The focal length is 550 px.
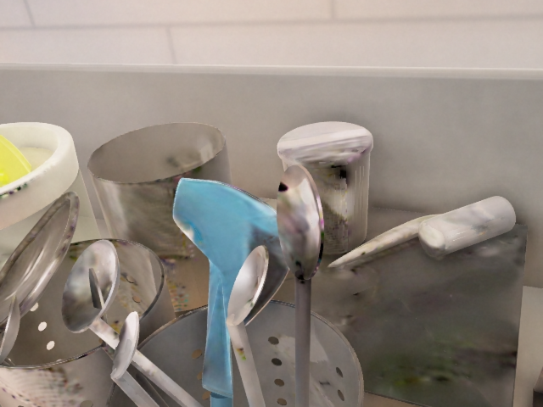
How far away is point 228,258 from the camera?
0.265 m

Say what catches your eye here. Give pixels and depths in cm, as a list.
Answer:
- long curved utensil [394,238]: 39.3 cm
- light grey cylinder [474,220]: 37.4 cm
- ladle [103,264]: 24.7 cm

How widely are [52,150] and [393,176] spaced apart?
276mm

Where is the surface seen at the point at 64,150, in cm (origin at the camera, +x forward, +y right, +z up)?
(40.1, -15.1, 3.9)

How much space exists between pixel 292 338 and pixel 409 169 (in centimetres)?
20.4

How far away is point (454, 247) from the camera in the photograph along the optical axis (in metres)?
0.371

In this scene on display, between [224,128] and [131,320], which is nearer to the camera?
[131,320]

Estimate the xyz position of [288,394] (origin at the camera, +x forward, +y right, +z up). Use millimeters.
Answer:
(292, 9, -101)

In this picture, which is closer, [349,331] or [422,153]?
[349,331]

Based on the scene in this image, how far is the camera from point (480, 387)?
0.286 metres

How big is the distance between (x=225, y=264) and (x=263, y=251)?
0.077 m

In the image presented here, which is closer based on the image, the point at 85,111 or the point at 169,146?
the point at 169,146

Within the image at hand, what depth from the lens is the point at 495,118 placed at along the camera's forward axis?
0.377m

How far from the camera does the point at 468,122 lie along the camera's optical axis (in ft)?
1.267

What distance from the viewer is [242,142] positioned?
47.4 centimetres

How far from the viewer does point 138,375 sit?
0.246 m

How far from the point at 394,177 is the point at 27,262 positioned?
0.889 feet

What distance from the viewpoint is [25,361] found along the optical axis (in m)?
0.316
